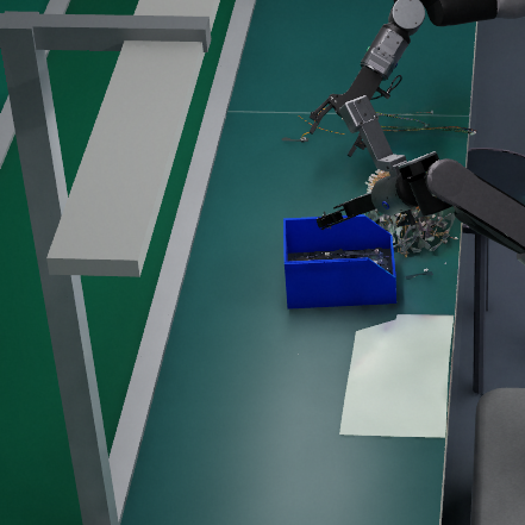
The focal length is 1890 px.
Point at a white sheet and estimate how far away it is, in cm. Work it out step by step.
Pixel: (398, 380)
Opposite edges: (349, 371), (447, 378)
Size in pixels = √((447 - 349)² + (378 - 371)²) = 98 px
True size ≈ 15.6 cm
Depth = focal length × true size / size in pixels = 1890 × 15.6 / 98 = 300.9 cm
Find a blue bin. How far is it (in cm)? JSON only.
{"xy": [350, 275], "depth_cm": 307.6}
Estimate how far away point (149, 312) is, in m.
3.103
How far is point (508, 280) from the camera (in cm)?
453.5
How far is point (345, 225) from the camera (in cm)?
315.9
